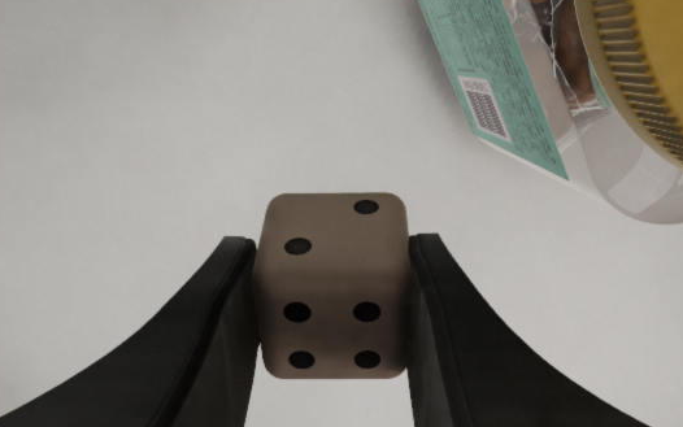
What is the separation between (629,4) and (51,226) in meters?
0.229

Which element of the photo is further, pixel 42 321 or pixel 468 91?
pixel 42 321

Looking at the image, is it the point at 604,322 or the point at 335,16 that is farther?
the point at 604,322

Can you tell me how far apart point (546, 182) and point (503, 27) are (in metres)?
0.125

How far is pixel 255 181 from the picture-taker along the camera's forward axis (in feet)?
0.822

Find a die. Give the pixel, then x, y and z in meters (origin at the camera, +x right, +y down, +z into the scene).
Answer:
(310, 271), at (-0.005, 0.010, 0.112)

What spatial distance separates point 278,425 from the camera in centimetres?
27.7

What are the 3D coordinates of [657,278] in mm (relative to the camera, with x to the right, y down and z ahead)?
(137, 28, 267)

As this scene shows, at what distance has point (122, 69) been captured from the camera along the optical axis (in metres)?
0.238

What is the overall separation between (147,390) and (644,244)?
0.241 metres

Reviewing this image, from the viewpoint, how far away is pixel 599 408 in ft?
0.234

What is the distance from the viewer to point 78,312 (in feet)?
0.857

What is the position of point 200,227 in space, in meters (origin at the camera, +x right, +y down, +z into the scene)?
(-0.057, 0.006, 0.254)

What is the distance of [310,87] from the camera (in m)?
0.242

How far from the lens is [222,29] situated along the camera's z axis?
23.6cm

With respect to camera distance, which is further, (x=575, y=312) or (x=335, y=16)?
(x=575, y=312)

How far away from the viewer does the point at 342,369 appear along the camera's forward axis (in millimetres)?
123

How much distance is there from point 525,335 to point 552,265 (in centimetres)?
3.4
